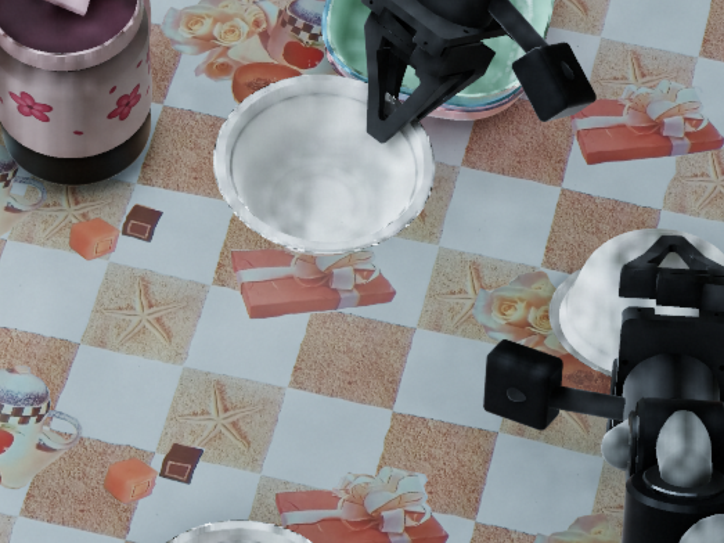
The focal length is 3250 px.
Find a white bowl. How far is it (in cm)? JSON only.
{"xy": [301, 201], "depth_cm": 204.0}
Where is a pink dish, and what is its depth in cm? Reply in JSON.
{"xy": [489, 112], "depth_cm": 213.3}
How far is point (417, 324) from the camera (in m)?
2.061
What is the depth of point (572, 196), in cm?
212.4
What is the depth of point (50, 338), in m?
2.036
